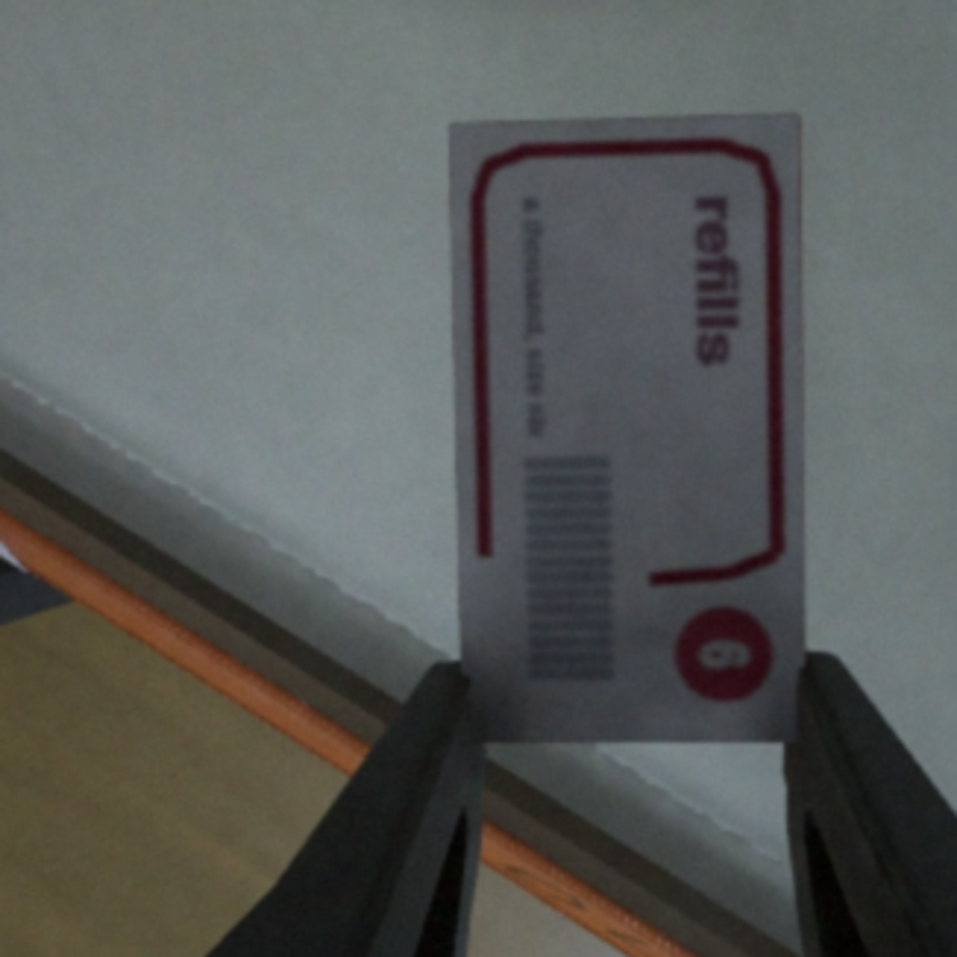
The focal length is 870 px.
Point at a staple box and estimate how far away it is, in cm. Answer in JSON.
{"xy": [694, 568], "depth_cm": 9.1}
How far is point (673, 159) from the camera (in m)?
0.090
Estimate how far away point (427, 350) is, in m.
0.186
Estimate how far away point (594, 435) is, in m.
0.091
